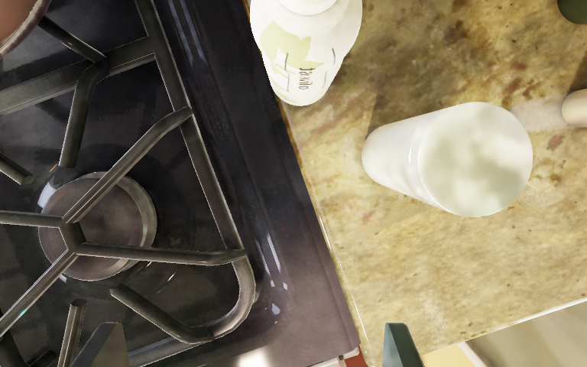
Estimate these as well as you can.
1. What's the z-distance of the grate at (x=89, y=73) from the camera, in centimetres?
27.1 centimetres
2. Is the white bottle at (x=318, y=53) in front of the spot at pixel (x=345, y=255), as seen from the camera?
yes
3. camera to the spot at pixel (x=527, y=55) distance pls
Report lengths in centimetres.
32.3 centimetres
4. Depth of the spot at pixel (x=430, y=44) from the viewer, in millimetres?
323 millimetres
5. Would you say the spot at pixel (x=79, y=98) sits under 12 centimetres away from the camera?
no
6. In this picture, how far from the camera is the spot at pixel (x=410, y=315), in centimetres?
34.3 centimetres
